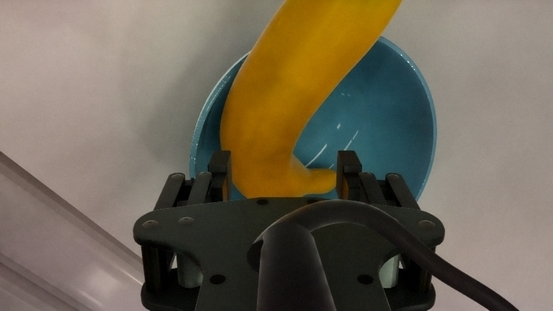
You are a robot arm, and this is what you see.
the spot at (374,68) forward separation from the fingertips along the tool axis: 9.9 cm
camera depth of the spot at (160,77): 29.4 cm
fingertips to the spot at (307,114) along approach axis: 1.9 cm
the spot at (160,77) left-right offset from the gripper axis: left by 7.6 cm
pre-approach end effector alignment for the spot at (374,68): right by 5.6 cm, up by 2.7 cm
